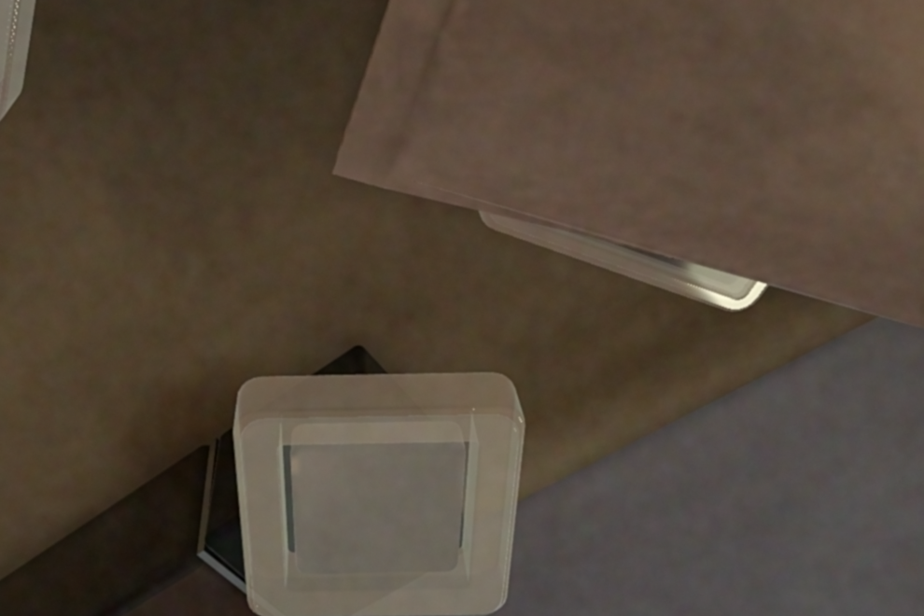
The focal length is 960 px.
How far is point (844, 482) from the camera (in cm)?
16.0
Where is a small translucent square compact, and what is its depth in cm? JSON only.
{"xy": [374, 454], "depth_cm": 14.0}
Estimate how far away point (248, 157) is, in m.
0.159
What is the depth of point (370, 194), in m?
0.163
